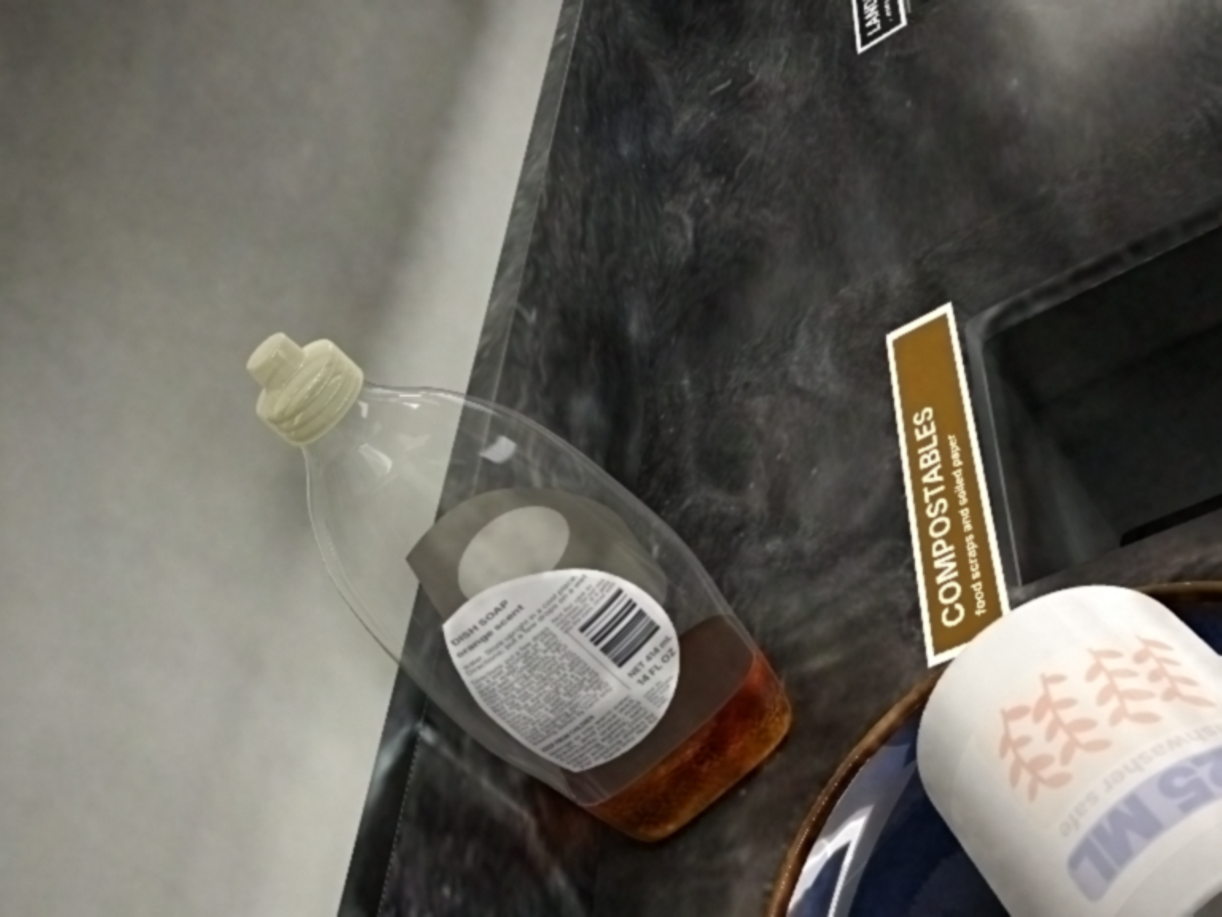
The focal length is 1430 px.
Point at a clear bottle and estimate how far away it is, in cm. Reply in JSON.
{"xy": [589, 698], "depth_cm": 46.7}
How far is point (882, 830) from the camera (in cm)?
44.1
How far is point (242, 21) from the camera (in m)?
0.607
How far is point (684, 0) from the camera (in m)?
1.075
